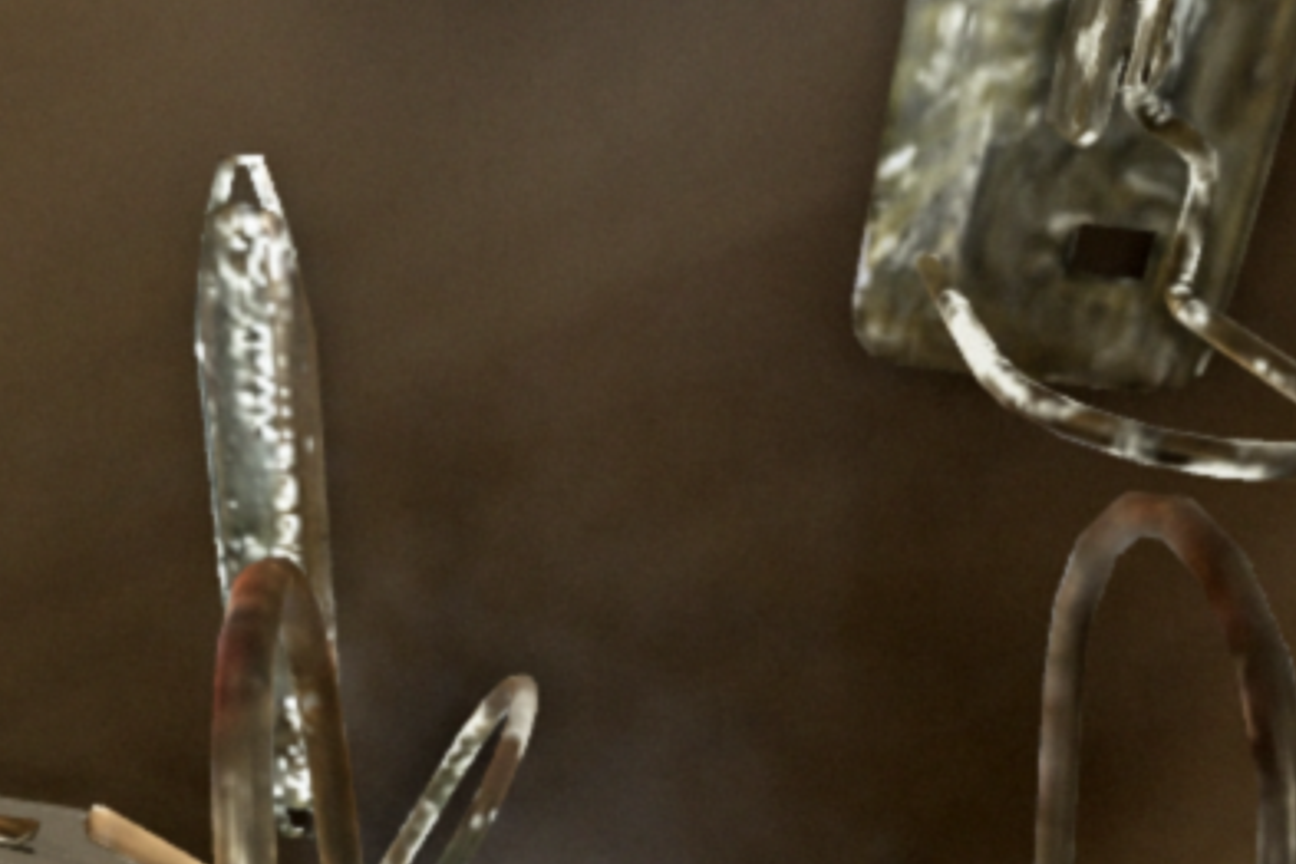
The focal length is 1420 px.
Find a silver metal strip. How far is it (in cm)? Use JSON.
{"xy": [255, 397], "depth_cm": 21.7}
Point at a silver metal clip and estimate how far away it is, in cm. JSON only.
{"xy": [1073, 120], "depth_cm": 18.5}
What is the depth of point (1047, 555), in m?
0.234
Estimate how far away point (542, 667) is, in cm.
24.4
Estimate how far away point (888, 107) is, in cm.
19.9
